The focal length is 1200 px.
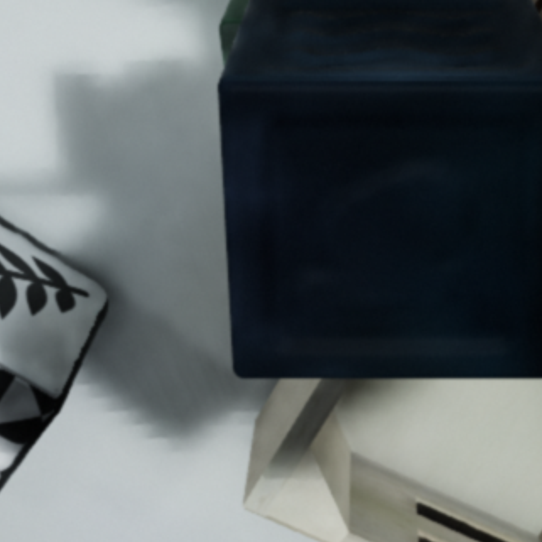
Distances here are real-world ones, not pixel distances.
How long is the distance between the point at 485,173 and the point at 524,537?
0.316 meters

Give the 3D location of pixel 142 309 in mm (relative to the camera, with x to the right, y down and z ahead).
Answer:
(-46, 14, 443)

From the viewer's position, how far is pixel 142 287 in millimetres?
438

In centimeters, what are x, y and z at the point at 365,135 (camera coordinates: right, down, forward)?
(1.4, -2.0, 18.0)

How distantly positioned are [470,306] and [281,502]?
0.233 m

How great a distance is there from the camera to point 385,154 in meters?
0.182

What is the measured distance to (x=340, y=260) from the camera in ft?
0.623

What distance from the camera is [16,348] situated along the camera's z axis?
0.369m

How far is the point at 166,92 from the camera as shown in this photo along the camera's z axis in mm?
404

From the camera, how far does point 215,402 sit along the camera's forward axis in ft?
1.505

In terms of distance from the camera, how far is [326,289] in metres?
0.192

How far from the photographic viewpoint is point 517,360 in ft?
0.640

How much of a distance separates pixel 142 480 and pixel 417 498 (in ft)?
0.352
